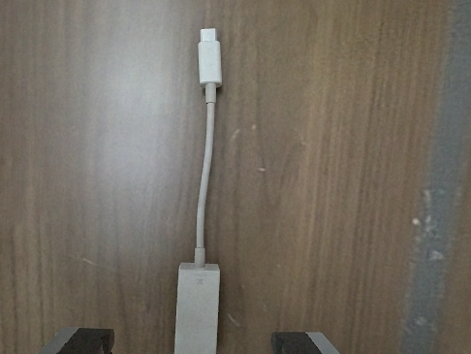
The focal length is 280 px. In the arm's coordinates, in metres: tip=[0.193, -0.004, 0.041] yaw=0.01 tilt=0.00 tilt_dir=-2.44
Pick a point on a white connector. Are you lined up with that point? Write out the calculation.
White connector: pixel (204, 335)
Where the gripper would land: (194, 292)
Offset right in the image ≈ 0.006 m
Offset up in the image ≈ -0.021 m
Image right, in the arm's axes = (cos(yaw), sin(yaw)) = (cos(0.01), sin(0.01)) = (1.000, 0.010)
Image up, in the arm's axes = (-sin(yaw), cos(yaw)) = (-0.010, 1.000)
Move = offset right × image right + offset up × image up = 0.006 × (1.000, 0.010) + (-0.021) × (-0.010, 1.000) = (0.006, -0.021) m
Goal = tip + move = (0.193, -0.004) + (0.006, -0.021) = (0.199, -0.025) m
Length of the move = √(0.006² + (-0.021)²) = 0.022 m
Lined up (within 0.02 m)? 0.022 ≥ 0.02, so no
